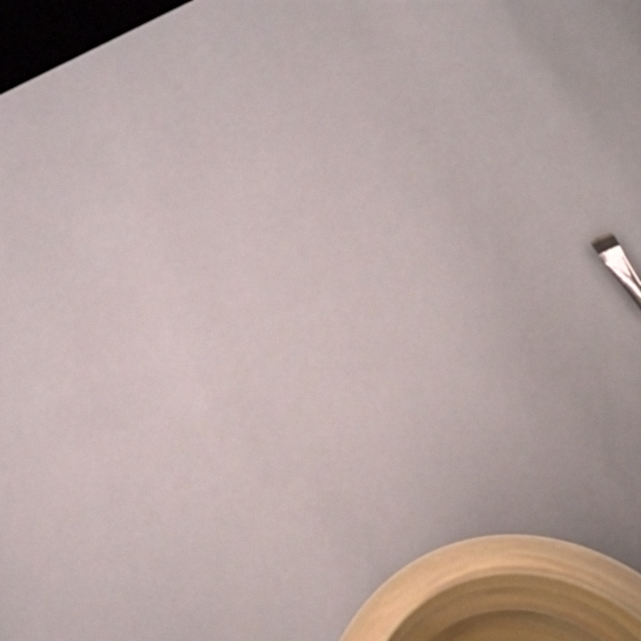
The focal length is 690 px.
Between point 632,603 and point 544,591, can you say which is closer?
point 632,603

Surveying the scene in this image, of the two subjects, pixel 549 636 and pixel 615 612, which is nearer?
pixel 615 612

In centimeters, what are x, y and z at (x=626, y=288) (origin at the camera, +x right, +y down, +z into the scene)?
(13.0, -1.3, 29.4)

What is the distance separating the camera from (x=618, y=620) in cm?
18.7

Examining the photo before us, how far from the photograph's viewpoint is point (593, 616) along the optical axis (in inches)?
8.40

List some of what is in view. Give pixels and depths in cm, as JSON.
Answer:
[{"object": "black makeup brush", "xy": [625, 270], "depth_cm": 29.7}]

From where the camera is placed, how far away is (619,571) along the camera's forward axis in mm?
167

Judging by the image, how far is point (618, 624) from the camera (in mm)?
208

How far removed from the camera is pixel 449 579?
0.171 m

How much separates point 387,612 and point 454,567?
20 millimetres

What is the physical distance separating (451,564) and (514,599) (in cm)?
6.4

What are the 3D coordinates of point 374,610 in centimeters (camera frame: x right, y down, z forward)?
(1.4, 7.3, 17.4)

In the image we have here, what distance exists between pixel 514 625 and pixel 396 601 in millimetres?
100

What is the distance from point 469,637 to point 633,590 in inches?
4.08

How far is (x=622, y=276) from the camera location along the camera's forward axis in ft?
0.972

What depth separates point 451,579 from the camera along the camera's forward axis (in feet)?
0.560

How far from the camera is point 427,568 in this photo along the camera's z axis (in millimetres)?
176

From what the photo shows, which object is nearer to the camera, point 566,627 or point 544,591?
point 544,591
